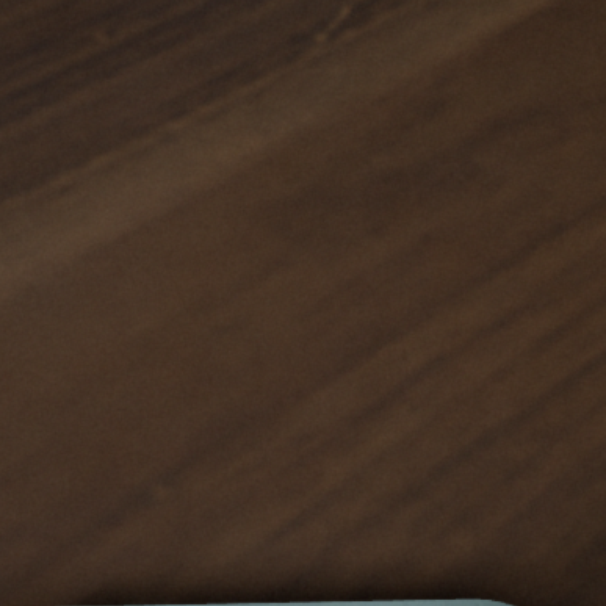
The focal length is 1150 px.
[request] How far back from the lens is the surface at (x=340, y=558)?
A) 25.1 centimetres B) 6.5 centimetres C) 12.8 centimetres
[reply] C) 12.8 centimetres
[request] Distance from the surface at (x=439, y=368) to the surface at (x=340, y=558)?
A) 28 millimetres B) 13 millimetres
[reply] A) 28 millimetres
